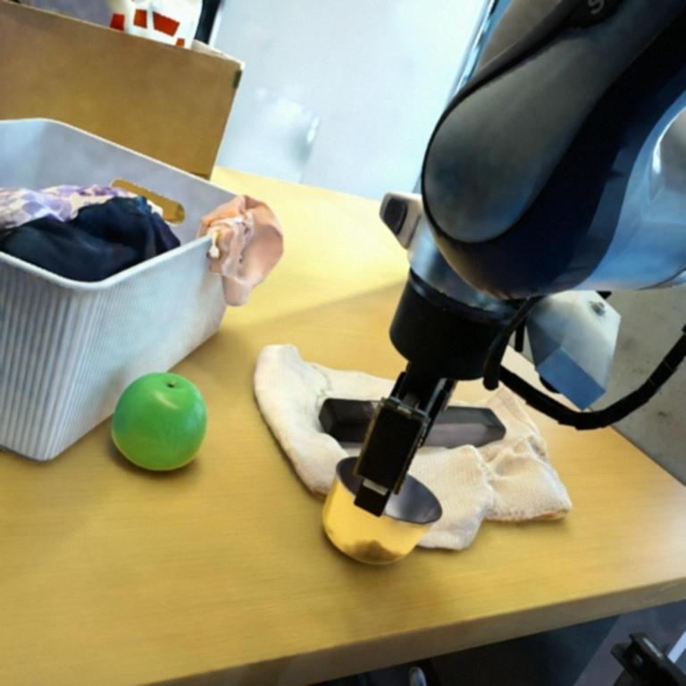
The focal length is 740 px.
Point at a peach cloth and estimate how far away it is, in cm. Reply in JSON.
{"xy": [235, 249], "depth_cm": 74.2}
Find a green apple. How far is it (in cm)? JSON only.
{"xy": [147, 412], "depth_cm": 58.8}
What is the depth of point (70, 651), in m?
0.442
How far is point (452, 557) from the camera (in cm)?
65.4
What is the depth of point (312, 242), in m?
1.371
